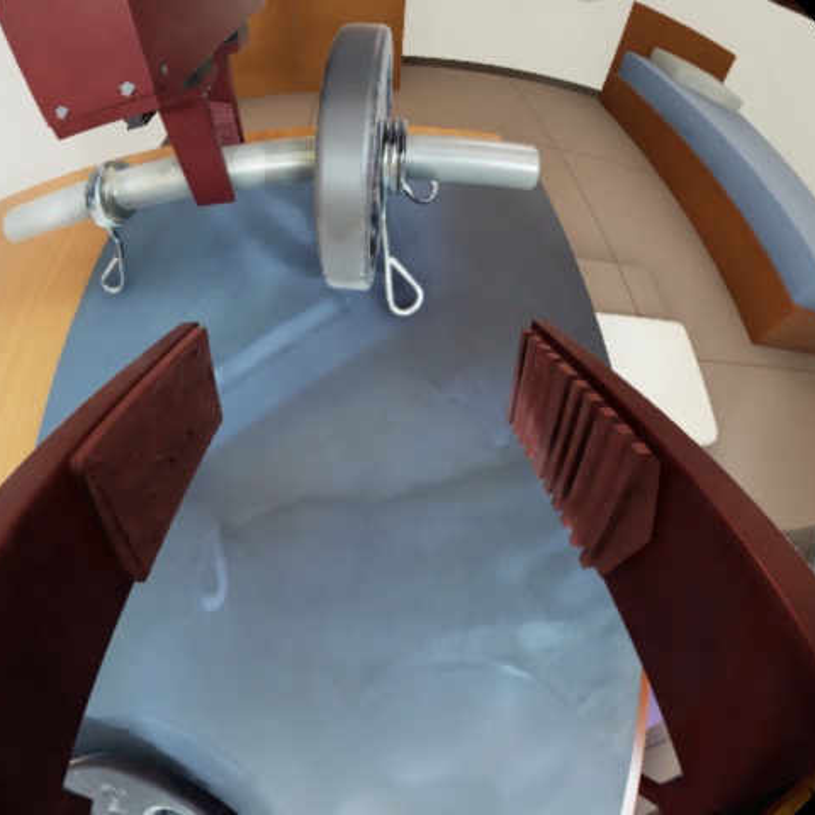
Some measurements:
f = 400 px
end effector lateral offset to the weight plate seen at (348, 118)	Left: 5 millimeters.
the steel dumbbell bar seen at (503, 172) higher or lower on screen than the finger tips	Higher.
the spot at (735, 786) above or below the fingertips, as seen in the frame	Below.
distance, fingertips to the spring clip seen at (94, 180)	220 millimeters.
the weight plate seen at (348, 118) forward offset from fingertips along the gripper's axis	86 millimeters.
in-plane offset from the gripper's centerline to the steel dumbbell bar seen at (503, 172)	Right: 73 millimeters, up: 50 millimeters.
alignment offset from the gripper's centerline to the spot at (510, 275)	Right: 98 millimeters, down: 16 millimeters.
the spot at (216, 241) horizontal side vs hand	Left.
